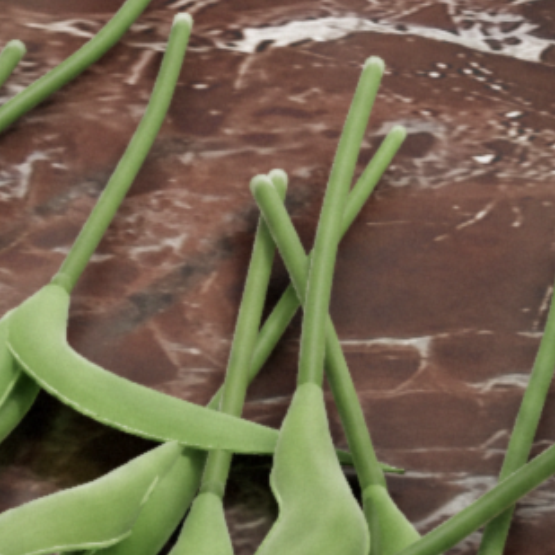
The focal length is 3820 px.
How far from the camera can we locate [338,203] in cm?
92.7

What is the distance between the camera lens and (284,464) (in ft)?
2.742

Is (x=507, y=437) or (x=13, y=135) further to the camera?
(x=13, y=135)

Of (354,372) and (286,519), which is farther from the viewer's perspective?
(354,372)

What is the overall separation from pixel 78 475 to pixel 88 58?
190 mm

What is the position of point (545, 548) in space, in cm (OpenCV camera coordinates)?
(5.9, 6.0, 83.8)

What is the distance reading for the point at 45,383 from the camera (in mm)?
869

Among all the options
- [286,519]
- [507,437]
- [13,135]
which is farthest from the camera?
[13,135]

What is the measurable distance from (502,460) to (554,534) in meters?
0.031

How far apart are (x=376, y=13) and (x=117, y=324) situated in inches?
6.81

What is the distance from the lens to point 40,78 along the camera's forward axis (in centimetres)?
101.4

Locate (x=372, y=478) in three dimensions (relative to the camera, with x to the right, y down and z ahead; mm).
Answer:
(21, 44, 836)

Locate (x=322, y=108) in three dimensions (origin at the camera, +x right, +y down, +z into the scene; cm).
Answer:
(1.2, -4.5, 101.0)

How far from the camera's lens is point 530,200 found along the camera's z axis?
0.968 meters

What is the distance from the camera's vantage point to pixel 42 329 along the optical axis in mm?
886

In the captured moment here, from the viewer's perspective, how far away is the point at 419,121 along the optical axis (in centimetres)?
100.4

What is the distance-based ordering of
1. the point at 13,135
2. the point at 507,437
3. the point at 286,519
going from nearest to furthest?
the point at 286,519
the point at 507,437
the point at 13,135

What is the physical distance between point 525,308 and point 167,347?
0.088 meters

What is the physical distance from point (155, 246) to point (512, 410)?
114 mm

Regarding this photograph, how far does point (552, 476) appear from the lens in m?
0.862

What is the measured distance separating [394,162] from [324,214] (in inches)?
2.63

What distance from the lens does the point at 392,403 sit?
2.917 feet
